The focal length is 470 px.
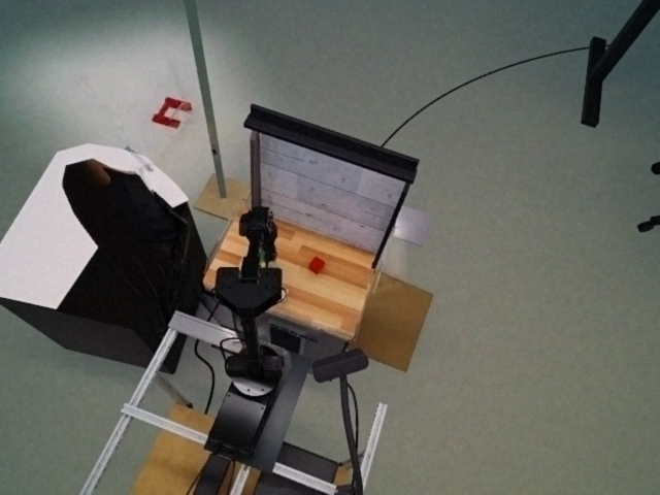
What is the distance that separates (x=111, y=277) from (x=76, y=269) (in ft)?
0.30

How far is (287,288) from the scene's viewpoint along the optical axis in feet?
3.87

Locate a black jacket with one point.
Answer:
(156, 267)

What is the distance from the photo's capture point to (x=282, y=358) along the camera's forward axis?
0.94m

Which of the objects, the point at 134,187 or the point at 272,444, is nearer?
the point at 272,444

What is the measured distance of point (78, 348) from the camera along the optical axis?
1515mm

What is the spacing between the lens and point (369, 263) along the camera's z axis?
4.048ft

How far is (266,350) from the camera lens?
0.99 meters

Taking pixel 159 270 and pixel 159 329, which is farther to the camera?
pixel 159 329

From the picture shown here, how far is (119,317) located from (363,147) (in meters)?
0.73

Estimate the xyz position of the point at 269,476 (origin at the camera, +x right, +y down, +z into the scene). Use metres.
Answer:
(-0.133, 0.505, 1.040)

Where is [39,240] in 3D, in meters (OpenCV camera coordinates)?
(-0.753, -0.017, 1.226)

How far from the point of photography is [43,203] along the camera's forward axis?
127.7 centimetres

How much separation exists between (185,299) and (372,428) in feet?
2.52

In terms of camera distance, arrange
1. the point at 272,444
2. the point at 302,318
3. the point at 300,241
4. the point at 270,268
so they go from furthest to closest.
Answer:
the point at 300,241 → the point at 302,318 → the point at 272,444 → the point at 270,268

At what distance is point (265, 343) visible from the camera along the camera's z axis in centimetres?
108.2

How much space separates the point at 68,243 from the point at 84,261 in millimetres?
70

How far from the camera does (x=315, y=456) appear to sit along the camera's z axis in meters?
1.07
